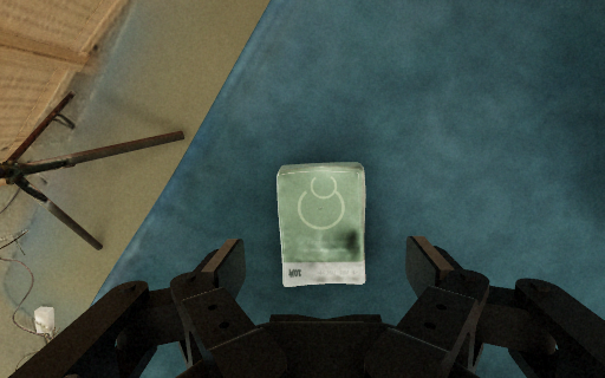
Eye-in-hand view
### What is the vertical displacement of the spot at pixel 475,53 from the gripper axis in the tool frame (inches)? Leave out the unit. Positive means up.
+4.1

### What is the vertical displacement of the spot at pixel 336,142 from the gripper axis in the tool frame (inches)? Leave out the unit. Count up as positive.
+2.0

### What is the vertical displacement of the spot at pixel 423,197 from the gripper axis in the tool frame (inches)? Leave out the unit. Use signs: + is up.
+0.6

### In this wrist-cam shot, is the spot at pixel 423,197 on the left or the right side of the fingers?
right

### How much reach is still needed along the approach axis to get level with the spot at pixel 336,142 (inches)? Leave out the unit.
2.2

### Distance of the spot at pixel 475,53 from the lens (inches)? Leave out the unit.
7.1

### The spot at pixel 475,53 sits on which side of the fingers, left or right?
right

